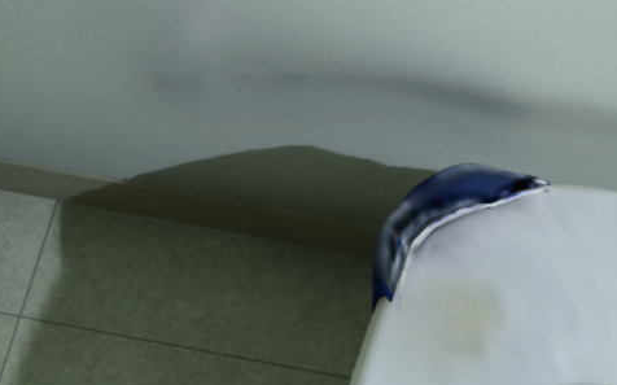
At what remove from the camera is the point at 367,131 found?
2660 mm

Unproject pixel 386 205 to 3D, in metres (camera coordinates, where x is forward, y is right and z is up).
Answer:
(2.820, 0.119, -0.020)

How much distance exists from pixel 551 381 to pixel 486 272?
0.167 meters

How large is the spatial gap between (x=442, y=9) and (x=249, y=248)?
0.707 m

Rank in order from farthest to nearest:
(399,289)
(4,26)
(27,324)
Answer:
(27,324) → (4,26) → (399,289)

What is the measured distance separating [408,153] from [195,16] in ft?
1.286

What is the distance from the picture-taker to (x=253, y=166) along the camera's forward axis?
9.199 ft

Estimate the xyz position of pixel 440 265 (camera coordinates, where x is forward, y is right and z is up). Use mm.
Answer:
(2347, 167, -92)

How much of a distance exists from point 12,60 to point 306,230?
1.777ft

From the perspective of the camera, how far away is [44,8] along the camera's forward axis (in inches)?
101.04

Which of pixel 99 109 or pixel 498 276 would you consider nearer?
pixel 498 276

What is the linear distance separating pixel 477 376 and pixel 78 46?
0.774m

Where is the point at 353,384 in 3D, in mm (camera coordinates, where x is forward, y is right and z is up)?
(2274, 55, -235)

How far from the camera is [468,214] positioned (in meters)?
2.389

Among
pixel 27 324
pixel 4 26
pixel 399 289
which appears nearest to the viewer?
pixel 399 289

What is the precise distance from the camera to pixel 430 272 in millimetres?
2343

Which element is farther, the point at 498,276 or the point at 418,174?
the point at 418,174

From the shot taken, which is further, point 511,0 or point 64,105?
point 64,105

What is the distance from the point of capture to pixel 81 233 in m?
2.967

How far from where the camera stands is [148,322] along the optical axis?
2.885 m

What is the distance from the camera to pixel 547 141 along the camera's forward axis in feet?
8.493

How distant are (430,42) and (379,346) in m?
0.427

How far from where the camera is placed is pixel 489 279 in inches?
91.87
